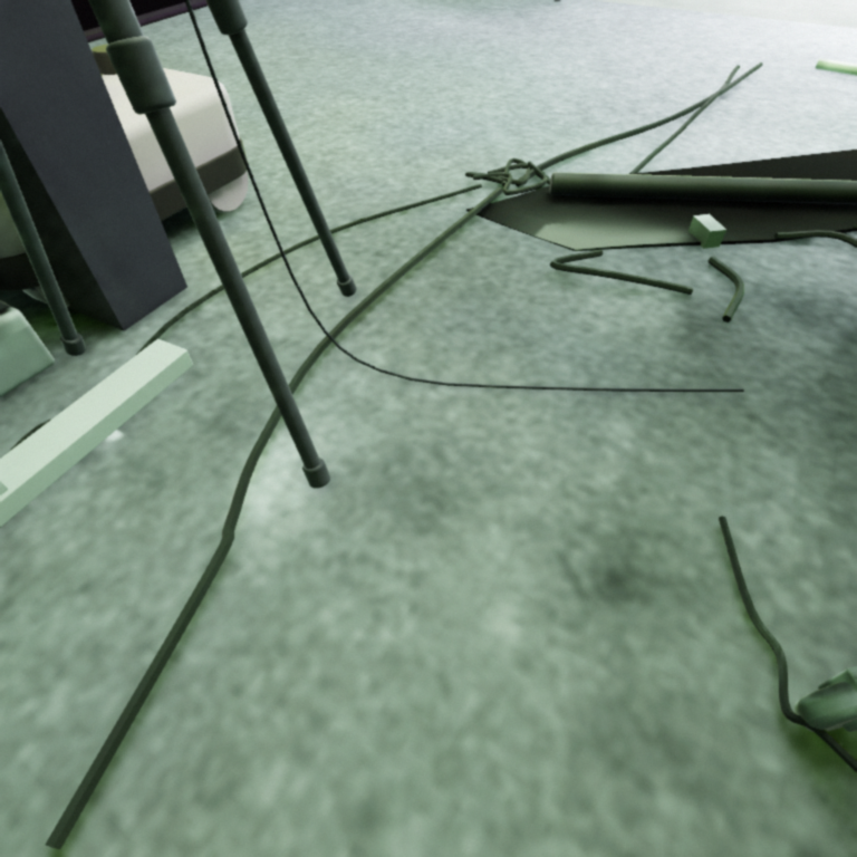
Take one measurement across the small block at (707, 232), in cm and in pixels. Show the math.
Actual span ~ 7.0 cm
Edges: (692, 219), (720, 243)
Span in pixels = sqrt((720 - 692)**2 + (243 - 219)**2) = 37 px
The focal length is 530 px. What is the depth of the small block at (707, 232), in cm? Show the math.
Distance = focal length * actual span / span in pixels = 530 * 7.0 / 37 = 100.3 cm
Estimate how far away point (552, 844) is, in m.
0.425
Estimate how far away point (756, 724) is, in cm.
47.9
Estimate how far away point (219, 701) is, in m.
0.497
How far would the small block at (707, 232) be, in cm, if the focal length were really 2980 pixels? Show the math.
Distance = focal length * actual span / span in pixels = 2980 * 7.0 / 37 = 563.8 cm
